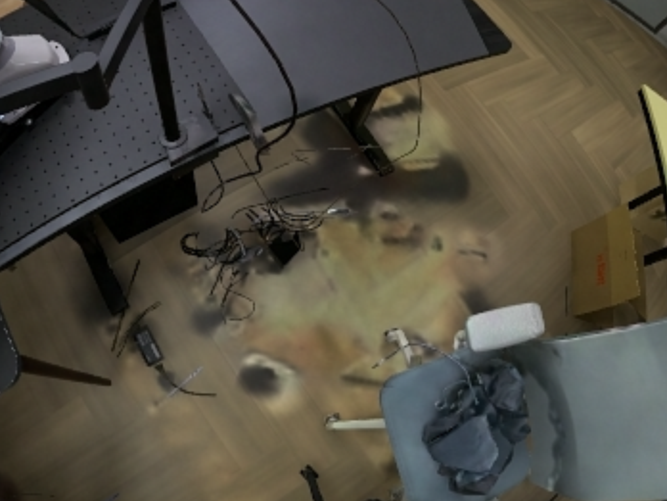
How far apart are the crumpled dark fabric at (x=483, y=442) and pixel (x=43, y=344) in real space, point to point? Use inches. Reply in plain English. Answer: About 60.6 inches apart.
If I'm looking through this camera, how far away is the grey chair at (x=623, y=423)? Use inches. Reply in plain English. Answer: Its depth is about 34.6 inches.
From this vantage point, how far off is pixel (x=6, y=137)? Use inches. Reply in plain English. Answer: Pixel (x=6, y=137) sits about 24.9 inches away.
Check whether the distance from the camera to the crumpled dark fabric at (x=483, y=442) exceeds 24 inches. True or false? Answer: True.
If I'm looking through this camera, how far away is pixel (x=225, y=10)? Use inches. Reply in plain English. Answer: Maybe 34.5 inches.
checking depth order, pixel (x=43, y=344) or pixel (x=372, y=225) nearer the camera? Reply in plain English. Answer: That's pixel (x=43, y=344).
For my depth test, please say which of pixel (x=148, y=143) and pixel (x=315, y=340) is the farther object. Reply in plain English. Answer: Pixel (x=315, y=340) is deeper.
